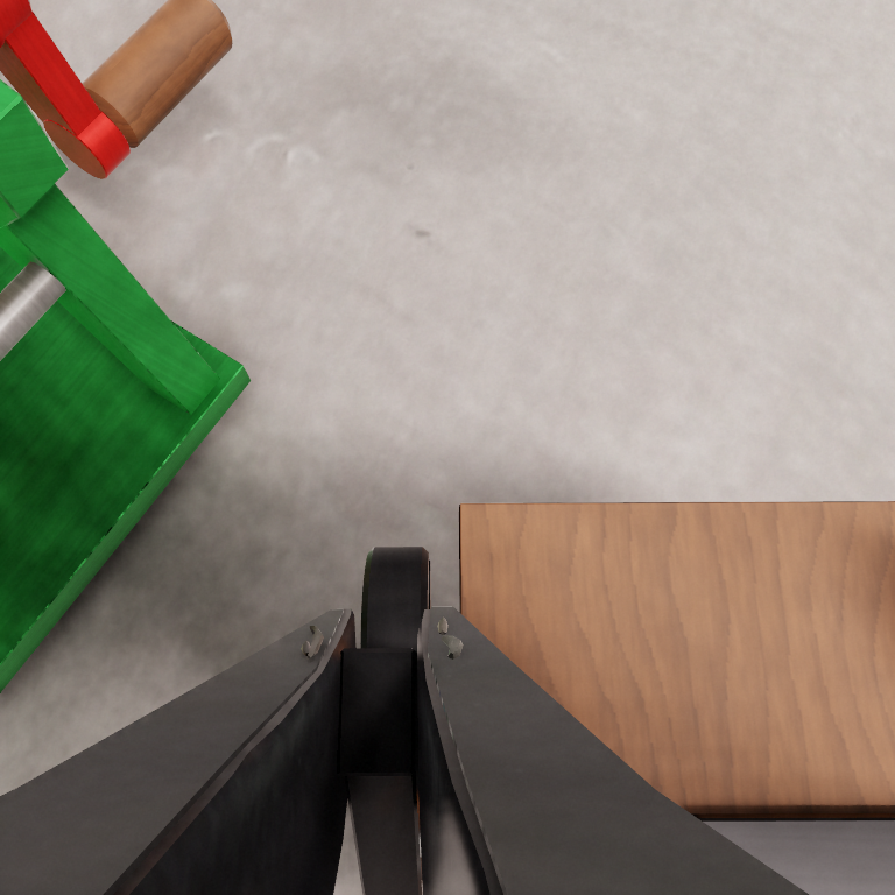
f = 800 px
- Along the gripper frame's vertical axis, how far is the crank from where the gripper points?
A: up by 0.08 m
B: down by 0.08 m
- A: up by 0.08 m
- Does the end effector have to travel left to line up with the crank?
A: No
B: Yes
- B: Yes
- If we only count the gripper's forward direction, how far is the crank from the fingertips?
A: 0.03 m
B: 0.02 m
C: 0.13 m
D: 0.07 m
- C: 0.13 m
